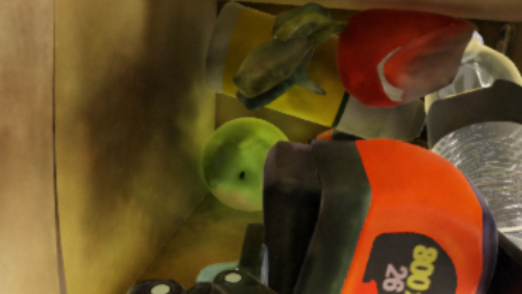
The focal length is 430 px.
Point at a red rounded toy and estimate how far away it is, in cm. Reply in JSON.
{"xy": [367, 48], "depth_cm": 24.3}
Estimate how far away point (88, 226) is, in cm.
19.2
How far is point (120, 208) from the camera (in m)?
0.220
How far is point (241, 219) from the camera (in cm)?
33.8
